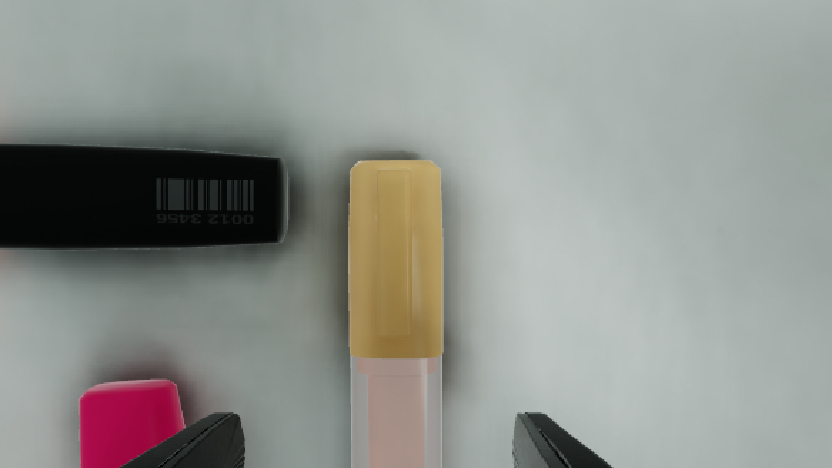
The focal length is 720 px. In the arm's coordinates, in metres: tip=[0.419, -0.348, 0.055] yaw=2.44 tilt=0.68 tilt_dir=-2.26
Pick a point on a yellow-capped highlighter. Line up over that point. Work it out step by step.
Yellow-capped highlighter: pixel (390, 418)
Going straight down, the gripper lands at: (388, 376)
Gap right in the picture ≈ 0.000 m
Gap up in the picture ≈ -0.011 m
Picture right, in the arm's axes = (cos(yaw), sin(yaw)) = (cos(2.44), sin(2.44)) = (-0.764, 0.645)
Picture up, in the arm's axes = (-sin(yaw), cos(yaw)) = (-0.645, -0.764)
Move = gap right × picture right + gap up × picture up = 0.000 × (-0.764, 0.645) + (-0.011) × (-0.645, -0.764) = (0.007, 0.008) m
Goal = tip + move = (0.419, -0.348) + (0.007, 0.008) = (0.426, -0.340) m
Length of the move = √(0.007² + 0.008²) = 0.011 m
Lined up before the move (within 0.02 m)? 0.011 < 0.02, so yes
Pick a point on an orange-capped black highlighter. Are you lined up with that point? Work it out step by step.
Orange-capped black highlighter: pixel (9, 177)
Going straight down, the gripper lands at: (388, 376)
Gap right in the picture ≈ -0.086 m
Gap up in the picture ≈ 0.046 m
Picture right, in the arm's axes = (cos(yaw), sin(yaw)) = (cos(2.44), sin(2.44)) = (-0.764, 0.645)
Picture up, in the arm's axes = (-sin(yaw), cos(yaw)) = (-0.645, -0.764)
Move = gap right × picture right + gap up × picture up = -0.086 × (-0.764, 0.645) + 0.046 × (-0.645, -0.764) = (0.036, -0.091) m
Goal = tip + move = (0.419, -0.348) + (0.036, -0.091) = (0.455, -0.439) m
Length of the move = √(0.036² + (-0.091)²) = 0.098 m
Lined up (within 0.02 m)? 0.098 ≥ 0.02, so no
